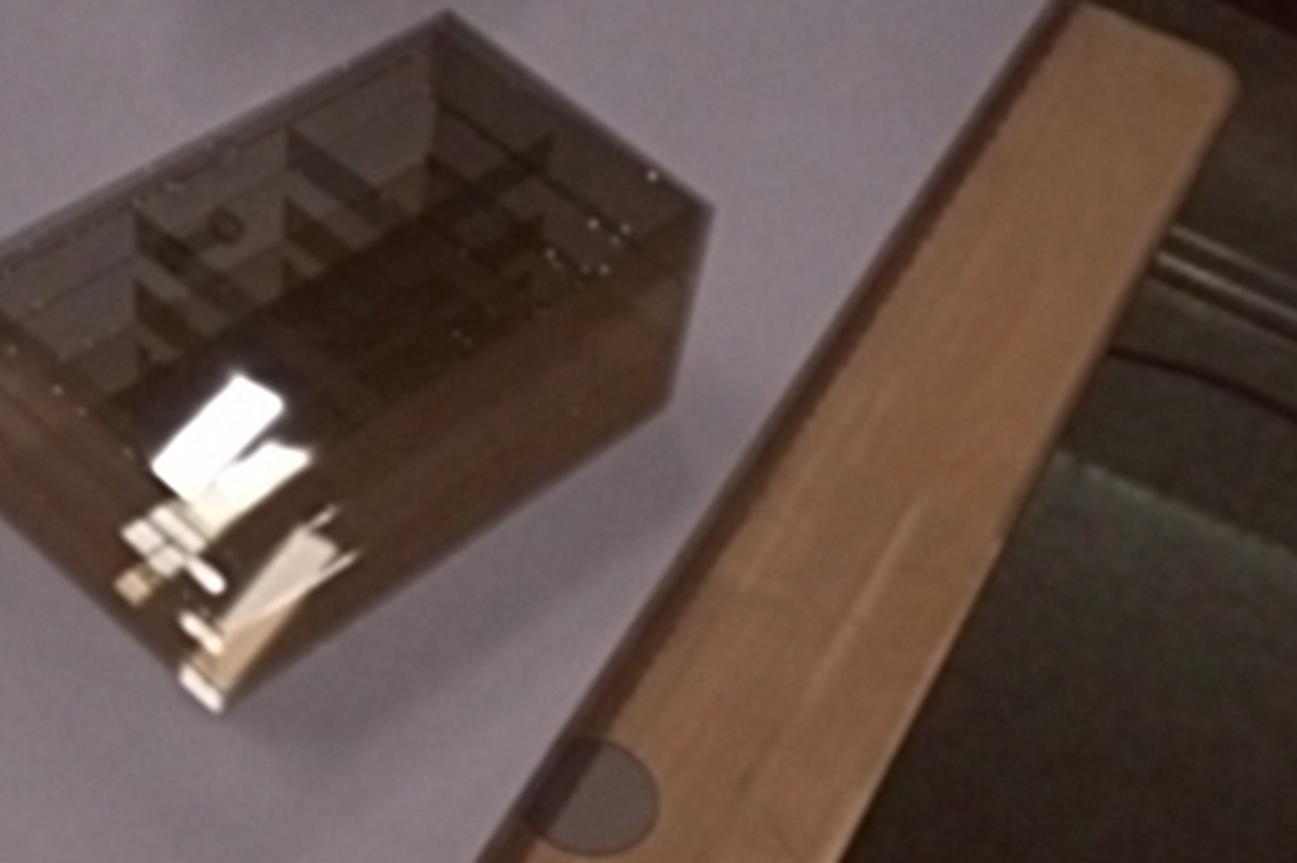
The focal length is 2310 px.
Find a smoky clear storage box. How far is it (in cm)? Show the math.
Position in the image: (435, 381)
Edge pixels: (18, 535), (612, 128)
Size in pixels = √((612 - 18)² + (535 - 128)²) = 720 px
Actual size ≈ 25.6 cm
Distance = focal length × actual size / size in pixels = 2310 × 25.6 / 720 = 82.1 cm
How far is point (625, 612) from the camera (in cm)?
83.3
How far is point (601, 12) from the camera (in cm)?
104.3
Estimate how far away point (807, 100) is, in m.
1.023
